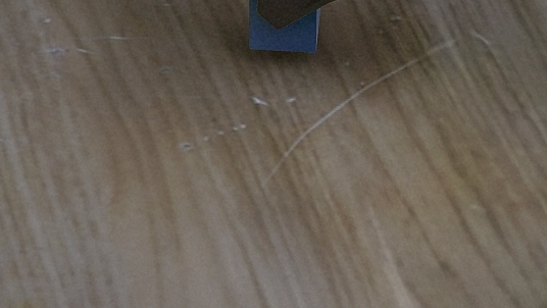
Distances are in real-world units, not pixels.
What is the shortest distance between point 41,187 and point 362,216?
4.67 inches

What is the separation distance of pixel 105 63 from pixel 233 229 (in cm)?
10.7

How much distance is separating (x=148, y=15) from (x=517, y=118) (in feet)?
0.51

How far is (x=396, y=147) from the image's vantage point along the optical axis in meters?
1.03

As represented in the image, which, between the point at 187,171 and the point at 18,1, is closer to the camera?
the point at 187,171

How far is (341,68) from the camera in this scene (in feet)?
3.48

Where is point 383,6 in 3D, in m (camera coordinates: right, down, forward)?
(0.044, -0.058, 1.091)

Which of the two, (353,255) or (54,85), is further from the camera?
(54,85)

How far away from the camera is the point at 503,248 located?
3.236ft

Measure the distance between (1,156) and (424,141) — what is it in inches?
6.21

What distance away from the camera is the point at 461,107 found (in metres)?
1.04

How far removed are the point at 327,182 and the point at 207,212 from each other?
47 mm

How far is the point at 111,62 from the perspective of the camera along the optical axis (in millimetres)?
1064

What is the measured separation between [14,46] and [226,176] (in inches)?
4.43

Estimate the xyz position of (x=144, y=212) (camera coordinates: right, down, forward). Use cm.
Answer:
(-4.7, 2.1, 100.0)

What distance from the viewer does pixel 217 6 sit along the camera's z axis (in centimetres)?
109.0

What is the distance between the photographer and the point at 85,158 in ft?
3.35

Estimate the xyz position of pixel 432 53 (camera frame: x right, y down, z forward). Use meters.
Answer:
(0.062, -0.039, 1.069)

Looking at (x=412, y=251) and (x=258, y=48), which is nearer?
(x=412, y=251)

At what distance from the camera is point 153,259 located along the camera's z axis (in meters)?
0.98

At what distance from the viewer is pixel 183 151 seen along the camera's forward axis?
102.5 cm
